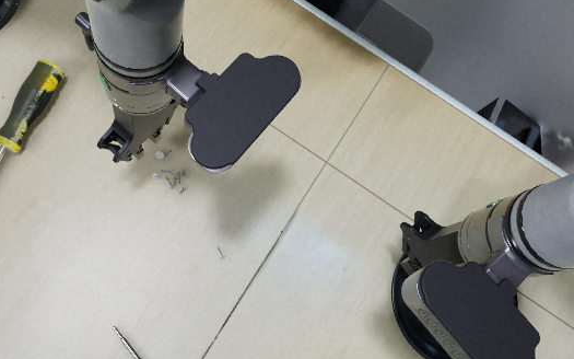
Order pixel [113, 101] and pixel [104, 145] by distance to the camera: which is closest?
Pixel [113, 101].

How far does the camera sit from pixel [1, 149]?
56.9 centimeters.

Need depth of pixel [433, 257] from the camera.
52.8 centimeters.

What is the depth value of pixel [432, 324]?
38.8 centimeters.

